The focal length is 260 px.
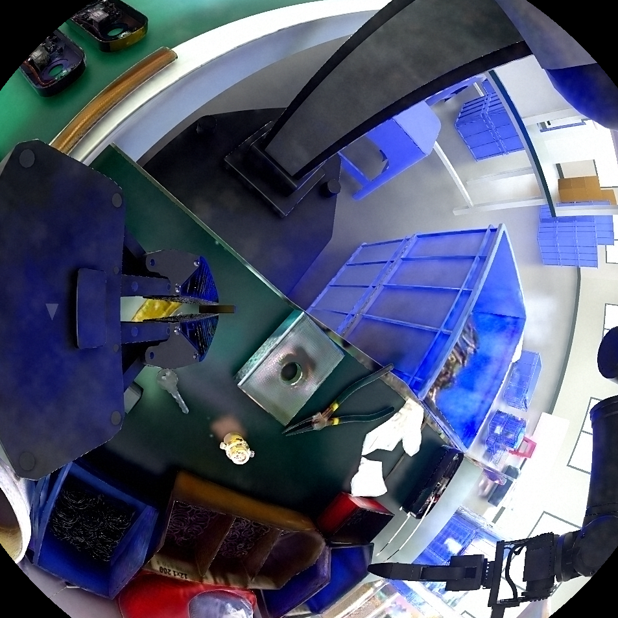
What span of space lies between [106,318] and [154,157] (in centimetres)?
74.9

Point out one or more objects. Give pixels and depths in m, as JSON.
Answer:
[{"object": "red box", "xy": [377, 515], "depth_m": 0.380}, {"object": "grey metal block", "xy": [281, 362], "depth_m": 0.265}, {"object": "pliers", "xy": [321, 421], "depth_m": 0.316}, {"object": "crumpled white tissue", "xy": [412, 415], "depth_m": 0.401}]

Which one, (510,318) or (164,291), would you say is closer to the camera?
(164,291)

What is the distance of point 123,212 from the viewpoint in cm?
6.6

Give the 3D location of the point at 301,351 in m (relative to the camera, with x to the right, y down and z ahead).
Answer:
(-0.008, 0.045, 0.275)

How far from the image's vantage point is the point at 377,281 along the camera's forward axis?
0.907 meters

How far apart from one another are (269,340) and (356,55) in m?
0.422

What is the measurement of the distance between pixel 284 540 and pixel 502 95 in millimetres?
1718

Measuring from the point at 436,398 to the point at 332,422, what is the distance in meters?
0.731

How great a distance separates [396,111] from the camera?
0.320 m

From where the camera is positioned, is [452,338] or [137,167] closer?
[137,167]

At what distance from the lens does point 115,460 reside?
20.7cm

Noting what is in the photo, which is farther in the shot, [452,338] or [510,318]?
[510,318]

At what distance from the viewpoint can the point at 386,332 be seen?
68.9 centimetres

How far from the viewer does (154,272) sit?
0.341 feet

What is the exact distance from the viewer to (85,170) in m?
0.046

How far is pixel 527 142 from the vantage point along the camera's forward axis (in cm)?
80.2

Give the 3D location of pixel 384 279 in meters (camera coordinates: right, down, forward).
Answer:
(0.249, -0.100, 0.851)
